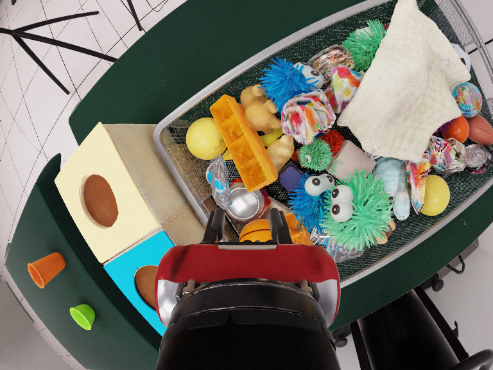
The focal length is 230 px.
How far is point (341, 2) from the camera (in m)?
0.260
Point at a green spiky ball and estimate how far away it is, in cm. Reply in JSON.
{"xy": [368, 216], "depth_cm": 22.3}
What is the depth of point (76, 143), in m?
1.222
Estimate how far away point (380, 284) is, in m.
0.356
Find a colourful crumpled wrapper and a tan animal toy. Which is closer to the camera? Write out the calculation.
Colourful crumpled wrapper: at (298, 115), depth ≈ 24.2 cm
Tan animal toy: at (264, 117), depth ≈ 27.2 cm
Comparison: 24.2 < 27.2
Closer: colourful crumpled wrapper
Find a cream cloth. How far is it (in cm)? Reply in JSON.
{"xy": [404, 69], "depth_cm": 19.2}
